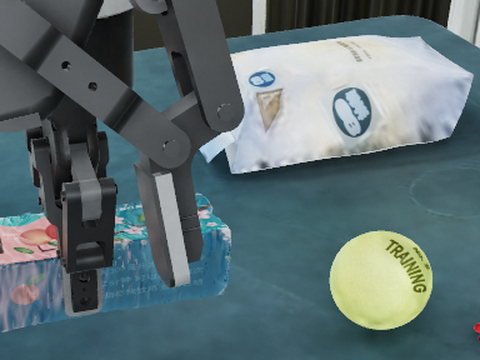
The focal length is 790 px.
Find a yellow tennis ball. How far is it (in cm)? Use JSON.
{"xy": [378, 283], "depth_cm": 50.4}
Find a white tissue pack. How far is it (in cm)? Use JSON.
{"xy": [366, 106], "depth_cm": 71.8}
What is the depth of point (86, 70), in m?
0.213
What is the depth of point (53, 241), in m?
0.453
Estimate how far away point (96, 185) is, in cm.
37.6
